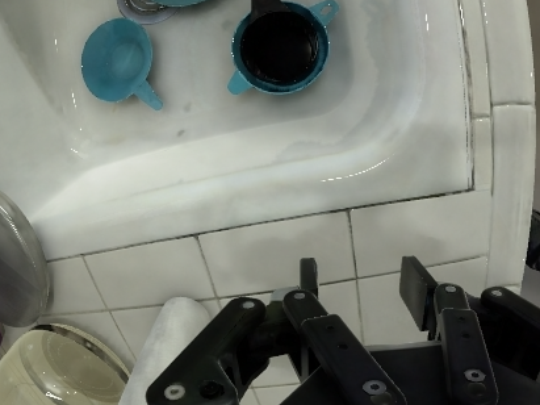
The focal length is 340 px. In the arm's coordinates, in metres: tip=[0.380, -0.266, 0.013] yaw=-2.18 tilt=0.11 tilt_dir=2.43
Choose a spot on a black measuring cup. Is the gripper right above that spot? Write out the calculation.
Black measuring cup: at (291, 42)
Spot straight below the gripper: (342, 218)
Offset right in the image ≈ -0.041 m
Offset up in the image ≈ 0.142 m
Image right, in the arm's axes = (cos(yaw), sin(yaw)) = (cos(-2.18), sin(-2.18)) = (-0.572, -0.820)
Image up, in the arm's axes = (-sin(yaw), cos(yaw)) = (0.820, -0.572)
Move = offset right × image right + offset up × image up = -0.041 × (-0.572, -0.820) + 0.142 × (0.820, -0.572) = (0.140, -0.048) m
Goal = tip + move = (0.380, -0.266) + (0.140, -0.048) = (0.520, -0.314) m
Length of the move = √(0.140² + (-0.048)²) = 0.148 m
Lined up (within 0.02 m)? 0.148 ≥ 0.02, so no
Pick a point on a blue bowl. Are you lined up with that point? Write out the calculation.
Blue bowl: at (118, 54)
Spot straight below the gripper: (342, 218)
Offset right in the image ≈ -0.258 m
Offset up in the image ≈ 0.152 m
Image right, in the arm's axes = (cos(yaw), sin(yaw)) = (cos(-2.18), sin(-2.18)) = (-0.572, -0.820)
Image up, in the arm's axes = (-sin(yaw), cos(yaw)) = (0.820, -0.572)
Move = offset right × image right + offset up × image up = -0.258 × (-0.572, -0.820) + 0.152 × (0.820, -0.572) = (0.272, 0.125) m
Goal = tip + move = (0.380, -0.266) + (0.272, 0.125) = (0.652, -0.141) m
Length of the move = √(0.272² + 0.125²) = 0.299 m
Lined up (within 0.02 m)? 0.299 ≥ 0.02, so no
